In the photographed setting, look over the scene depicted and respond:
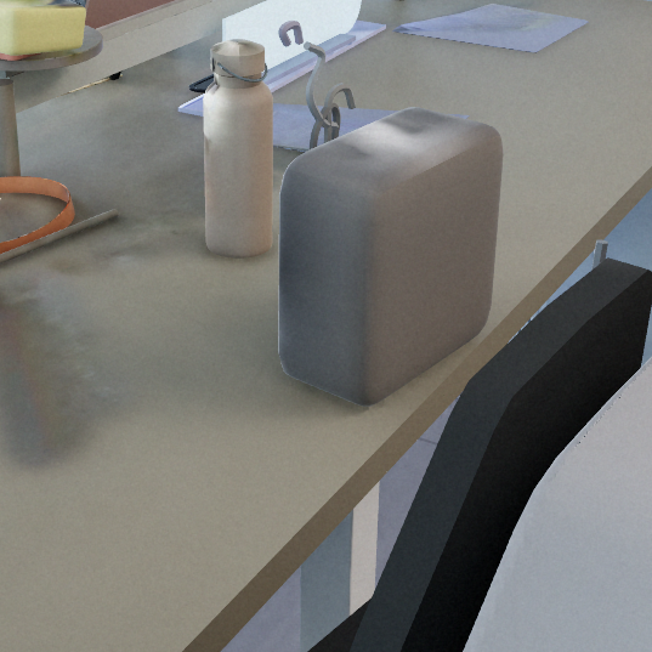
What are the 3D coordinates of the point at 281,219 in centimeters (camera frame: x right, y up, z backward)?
(-3.5, 8.3, -105.2)

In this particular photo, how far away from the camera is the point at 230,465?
1020 millimetres

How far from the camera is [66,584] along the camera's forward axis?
35.09 inches

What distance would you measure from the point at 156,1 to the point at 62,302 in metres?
0.571

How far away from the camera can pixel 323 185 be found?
1019 millimetres

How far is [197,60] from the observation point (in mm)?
1942

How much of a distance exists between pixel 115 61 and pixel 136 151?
11.4cm

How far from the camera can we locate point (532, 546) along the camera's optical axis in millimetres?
494

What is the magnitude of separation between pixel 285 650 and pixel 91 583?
1.086 meters

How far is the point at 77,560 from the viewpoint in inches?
35.99

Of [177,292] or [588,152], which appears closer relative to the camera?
[177,292]

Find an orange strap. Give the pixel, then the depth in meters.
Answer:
[18, 186], 1.482 meters

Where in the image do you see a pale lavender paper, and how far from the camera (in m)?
(477, 30), 2.088 m

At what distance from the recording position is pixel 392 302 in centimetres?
105.3

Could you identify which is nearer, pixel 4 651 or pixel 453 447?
pixel 453 447

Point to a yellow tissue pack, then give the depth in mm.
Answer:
(6, 26), 1357 mm

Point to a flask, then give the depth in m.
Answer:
(232, 226), 1.326 m

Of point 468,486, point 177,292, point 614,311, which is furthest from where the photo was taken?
point 177,292

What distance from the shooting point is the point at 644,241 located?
2.457 meters

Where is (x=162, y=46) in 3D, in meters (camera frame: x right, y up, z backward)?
(-0.207, 0.353, -1.686)

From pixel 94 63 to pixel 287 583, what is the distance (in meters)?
0.881
